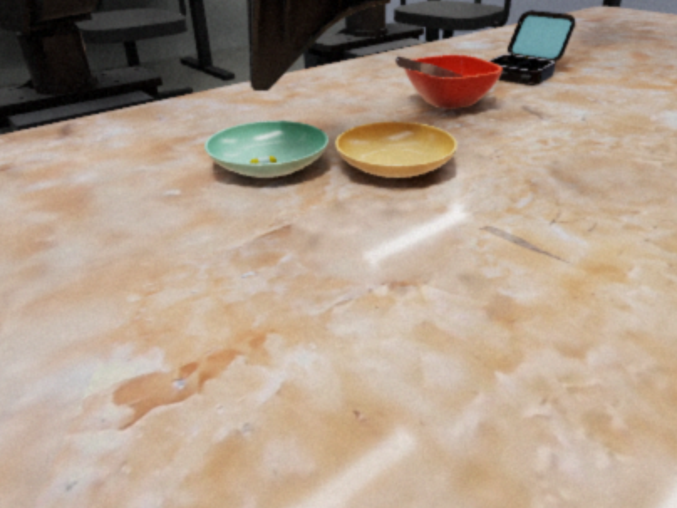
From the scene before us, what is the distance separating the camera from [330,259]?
13.63 inches

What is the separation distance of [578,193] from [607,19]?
30.90 inches

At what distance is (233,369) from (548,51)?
618 millimetres

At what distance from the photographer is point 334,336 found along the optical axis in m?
0.285

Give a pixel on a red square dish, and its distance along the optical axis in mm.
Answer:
[443,91], 560 mm

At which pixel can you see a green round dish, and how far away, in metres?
[270, 134], 0.505 metres

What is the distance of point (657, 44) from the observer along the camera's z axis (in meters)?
0.833

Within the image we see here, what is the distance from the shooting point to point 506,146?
1.623 feet

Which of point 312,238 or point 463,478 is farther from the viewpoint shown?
point 312,238

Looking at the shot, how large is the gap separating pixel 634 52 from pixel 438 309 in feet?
2.273

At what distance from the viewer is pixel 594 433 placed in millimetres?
226

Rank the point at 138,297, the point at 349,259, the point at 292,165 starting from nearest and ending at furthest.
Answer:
the point at 138,297
the point at 349,259
the point at 292,165

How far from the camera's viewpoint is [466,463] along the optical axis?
0.217m

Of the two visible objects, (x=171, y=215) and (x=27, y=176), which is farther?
(x=27, y=176)

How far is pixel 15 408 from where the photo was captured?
253 mm

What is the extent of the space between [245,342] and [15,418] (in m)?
0.100

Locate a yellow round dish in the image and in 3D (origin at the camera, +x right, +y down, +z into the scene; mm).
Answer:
(372, 146), at (31, -92, 487)

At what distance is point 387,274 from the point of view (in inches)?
12.99

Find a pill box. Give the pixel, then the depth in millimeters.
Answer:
(538, 57), 702 millimeters

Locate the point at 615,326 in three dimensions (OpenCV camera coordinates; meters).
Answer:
(0.143, 0.037, 0.282)

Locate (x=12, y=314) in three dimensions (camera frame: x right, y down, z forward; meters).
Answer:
(-0.171, 0.032, 0.311)
